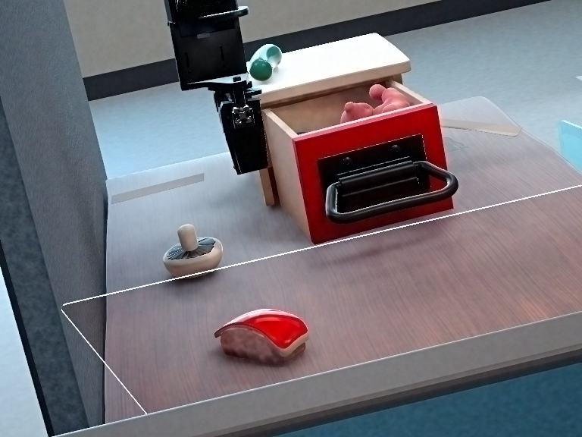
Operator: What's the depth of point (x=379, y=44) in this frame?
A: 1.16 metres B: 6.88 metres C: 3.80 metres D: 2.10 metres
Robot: A: 1.16 metres
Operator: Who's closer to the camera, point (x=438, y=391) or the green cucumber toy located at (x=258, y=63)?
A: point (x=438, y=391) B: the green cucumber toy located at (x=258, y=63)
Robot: A: point (x=438, y=391)
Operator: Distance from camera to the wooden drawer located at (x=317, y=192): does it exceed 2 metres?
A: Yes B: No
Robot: B: No
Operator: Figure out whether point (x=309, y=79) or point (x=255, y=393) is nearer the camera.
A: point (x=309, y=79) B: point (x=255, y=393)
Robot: B: point (x=255, y=393)
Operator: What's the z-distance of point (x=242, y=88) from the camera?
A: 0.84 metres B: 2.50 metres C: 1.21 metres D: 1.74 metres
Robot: A: 0.84 metres
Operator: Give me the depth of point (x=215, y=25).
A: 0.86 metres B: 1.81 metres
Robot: A: 0.86 metres
